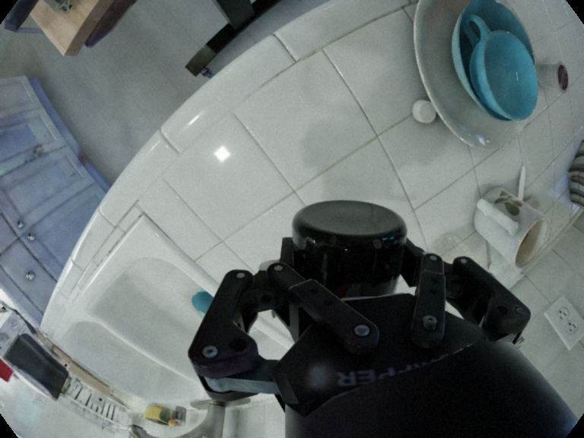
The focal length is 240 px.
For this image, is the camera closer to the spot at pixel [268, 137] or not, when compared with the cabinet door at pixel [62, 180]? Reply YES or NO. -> YES.
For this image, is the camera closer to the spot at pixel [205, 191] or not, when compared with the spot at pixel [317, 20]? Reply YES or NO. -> NO.
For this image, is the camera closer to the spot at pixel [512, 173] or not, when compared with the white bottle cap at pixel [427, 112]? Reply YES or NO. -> NO.
